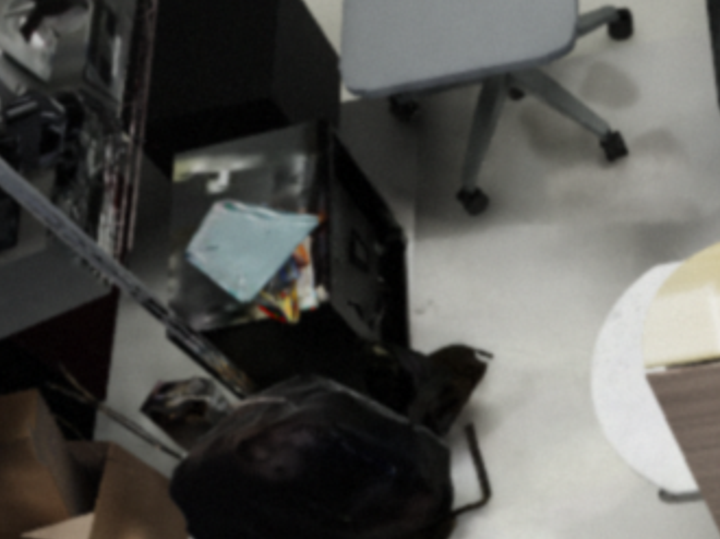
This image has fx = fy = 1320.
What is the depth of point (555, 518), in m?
2.604
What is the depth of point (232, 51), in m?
2.838
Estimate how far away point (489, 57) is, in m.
2.476
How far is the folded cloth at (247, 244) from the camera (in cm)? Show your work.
Actual size ≈ 22.7 cm
Edges: (201, 222), (314, 276)
Size in the image = sqrt((314 - 201)^2 + (276 - 222)^2) = 125 px
Depth = focal length * actual size / size in the image = 1320 * 22.7 / 125 = 239.7 cm
